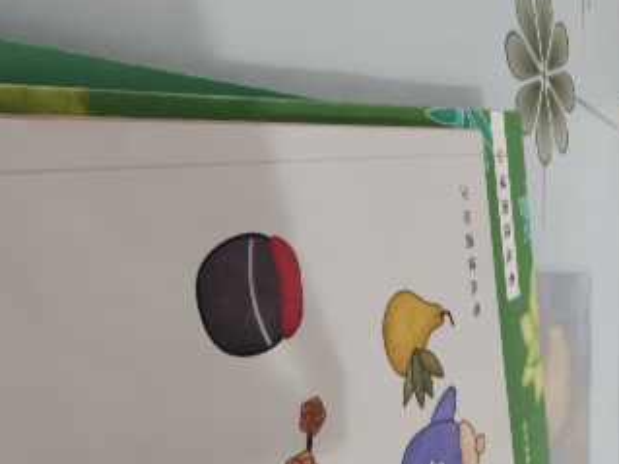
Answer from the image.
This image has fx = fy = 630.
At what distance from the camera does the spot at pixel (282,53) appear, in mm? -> Roughly 172 mm from the viewpoint.
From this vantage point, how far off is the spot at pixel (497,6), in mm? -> About 264 mm from the camera.
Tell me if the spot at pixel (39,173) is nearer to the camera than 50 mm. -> No.
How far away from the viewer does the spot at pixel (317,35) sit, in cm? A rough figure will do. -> Estimated at 18 cm.
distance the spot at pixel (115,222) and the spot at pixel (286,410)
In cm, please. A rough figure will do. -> About 5 cm.
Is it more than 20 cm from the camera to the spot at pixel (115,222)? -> No.
